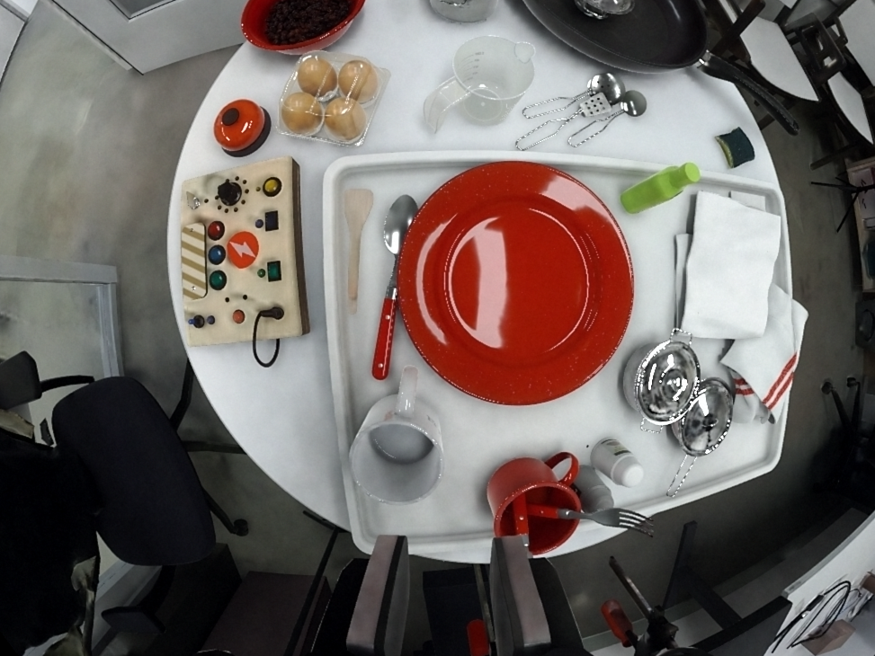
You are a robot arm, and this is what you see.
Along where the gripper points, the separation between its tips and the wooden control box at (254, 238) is 0.286 meters.
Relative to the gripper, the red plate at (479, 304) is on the right.
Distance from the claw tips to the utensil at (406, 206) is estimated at 0.340 meters.
